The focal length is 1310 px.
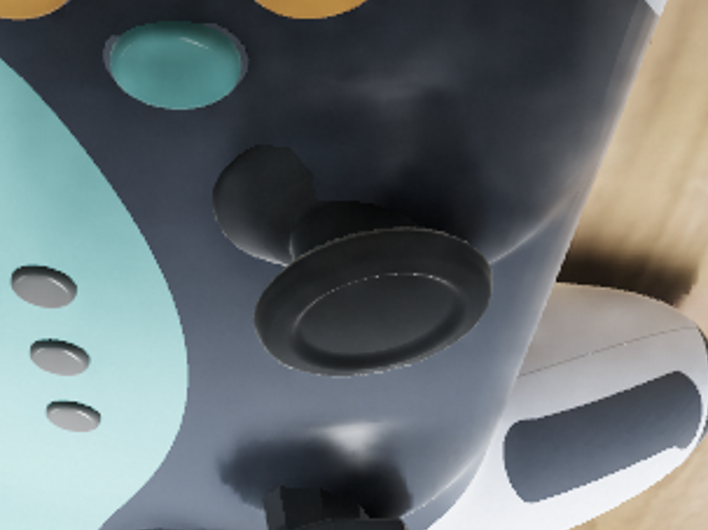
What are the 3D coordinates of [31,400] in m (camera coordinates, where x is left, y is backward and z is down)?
(0.032, -0.126, 0.013)

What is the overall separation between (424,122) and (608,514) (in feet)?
0.663

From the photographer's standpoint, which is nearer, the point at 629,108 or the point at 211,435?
the point at 211,435

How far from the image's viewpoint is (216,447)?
133 mm

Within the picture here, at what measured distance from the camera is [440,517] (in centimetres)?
15.9

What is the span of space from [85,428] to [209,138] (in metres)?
0.047

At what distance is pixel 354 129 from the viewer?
0.089 m

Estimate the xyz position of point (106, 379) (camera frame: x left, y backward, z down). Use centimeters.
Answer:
(2.3, -12.1, 1.1)

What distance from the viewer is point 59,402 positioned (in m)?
0.125

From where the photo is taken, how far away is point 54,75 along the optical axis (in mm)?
86

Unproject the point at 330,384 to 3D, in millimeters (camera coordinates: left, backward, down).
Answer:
(2, -122, 11)

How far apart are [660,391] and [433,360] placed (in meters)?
0.068

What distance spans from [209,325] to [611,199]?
3.31 inches

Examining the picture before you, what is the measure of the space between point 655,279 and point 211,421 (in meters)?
0.093

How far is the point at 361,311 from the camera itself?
0.300 feet

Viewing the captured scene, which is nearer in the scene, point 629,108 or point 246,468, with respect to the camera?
point 246,468

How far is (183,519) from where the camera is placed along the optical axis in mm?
149

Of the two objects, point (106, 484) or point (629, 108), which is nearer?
point (106, 484)

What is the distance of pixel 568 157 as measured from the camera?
0.097 m

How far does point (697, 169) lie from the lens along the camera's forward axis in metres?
0.175
